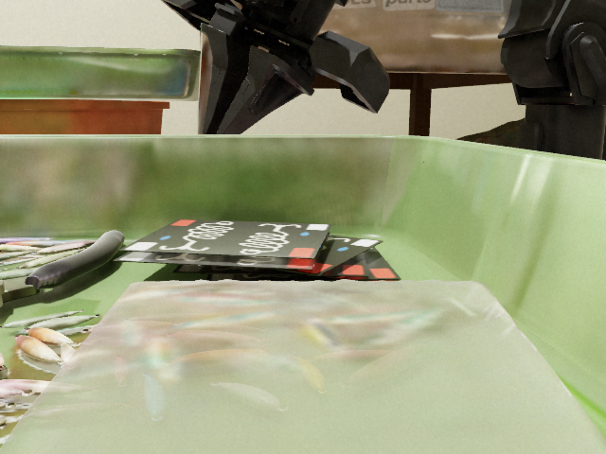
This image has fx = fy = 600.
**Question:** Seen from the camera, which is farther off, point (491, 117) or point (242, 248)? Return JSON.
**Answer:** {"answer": "point (491, 117)"}

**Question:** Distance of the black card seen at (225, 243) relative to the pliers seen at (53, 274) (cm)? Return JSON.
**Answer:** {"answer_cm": 5.9}

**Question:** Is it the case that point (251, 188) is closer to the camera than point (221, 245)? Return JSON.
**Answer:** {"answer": false}

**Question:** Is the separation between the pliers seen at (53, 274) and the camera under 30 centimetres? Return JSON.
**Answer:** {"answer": true}

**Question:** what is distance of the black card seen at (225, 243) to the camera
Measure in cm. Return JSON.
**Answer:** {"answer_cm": 21.6}

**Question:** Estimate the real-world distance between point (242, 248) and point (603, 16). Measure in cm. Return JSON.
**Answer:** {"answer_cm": 38.8}

